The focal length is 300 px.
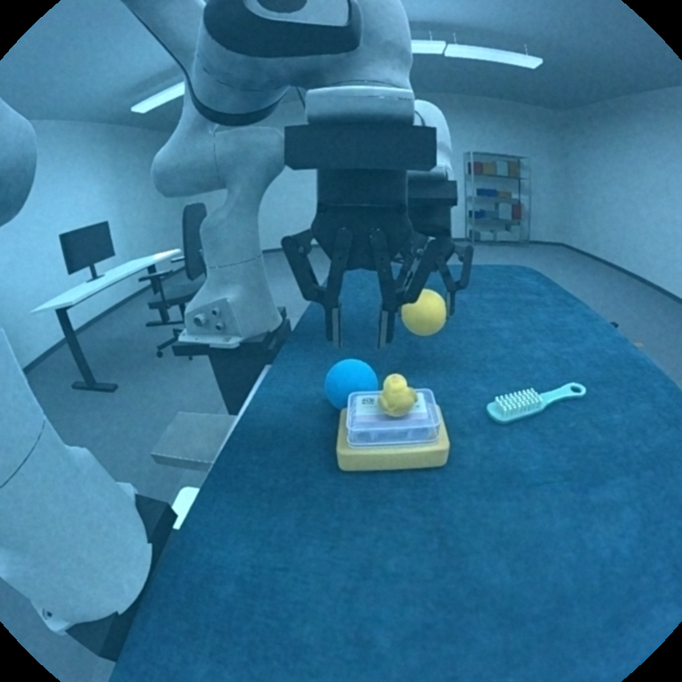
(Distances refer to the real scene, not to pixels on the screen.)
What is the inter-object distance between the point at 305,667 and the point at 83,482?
0.680ft

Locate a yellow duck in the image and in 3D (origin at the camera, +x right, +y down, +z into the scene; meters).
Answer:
(400, 394), at (0.054, 0.049, 0.270)

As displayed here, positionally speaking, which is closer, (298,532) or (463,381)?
(298,532)

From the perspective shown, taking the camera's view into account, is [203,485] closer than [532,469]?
No

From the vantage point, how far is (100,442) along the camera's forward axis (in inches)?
51.32

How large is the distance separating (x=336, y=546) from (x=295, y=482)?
0.273 ft

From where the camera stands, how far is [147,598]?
6.03 inches

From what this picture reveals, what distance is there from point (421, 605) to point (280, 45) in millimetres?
390

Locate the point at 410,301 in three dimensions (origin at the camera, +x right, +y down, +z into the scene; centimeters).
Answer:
(5.9, -3.3, 25.1)

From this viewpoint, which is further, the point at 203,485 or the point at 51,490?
the point at 203,485

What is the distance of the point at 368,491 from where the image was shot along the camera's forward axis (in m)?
0.263

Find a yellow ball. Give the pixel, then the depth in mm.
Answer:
(418, 321), 388 mm

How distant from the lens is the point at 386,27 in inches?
5.50

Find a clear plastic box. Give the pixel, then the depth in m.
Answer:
[375, 432], 0.268 m

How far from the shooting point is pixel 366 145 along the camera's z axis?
15.0 cm

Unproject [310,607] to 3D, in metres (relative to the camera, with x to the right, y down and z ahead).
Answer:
(-0.023, 0.198, 0.164)

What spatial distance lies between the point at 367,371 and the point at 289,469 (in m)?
0.140

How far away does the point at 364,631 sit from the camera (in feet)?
0.473

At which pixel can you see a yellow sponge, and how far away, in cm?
[356,459], 27.7 cm

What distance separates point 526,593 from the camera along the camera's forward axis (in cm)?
14.3

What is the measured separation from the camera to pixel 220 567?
193 millimetres
